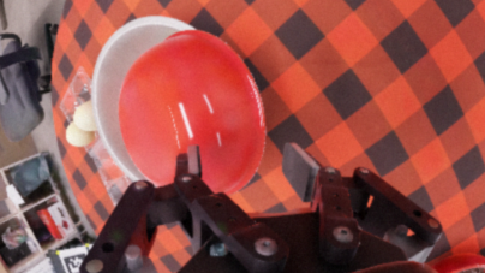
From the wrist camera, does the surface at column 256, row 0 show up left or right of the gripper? right
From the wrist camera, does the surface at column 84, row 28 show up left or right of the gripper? left
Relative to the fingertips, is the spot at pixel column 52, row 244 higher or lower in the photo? lower
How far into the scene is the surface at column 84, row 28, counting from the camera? about 40.1 centimeters
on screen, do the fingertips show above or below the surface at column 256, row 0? below
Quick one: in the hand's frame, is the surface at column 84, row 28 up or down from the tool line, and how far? up by 9.3 centimeters
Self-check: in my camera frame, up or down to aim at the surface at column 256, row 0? up
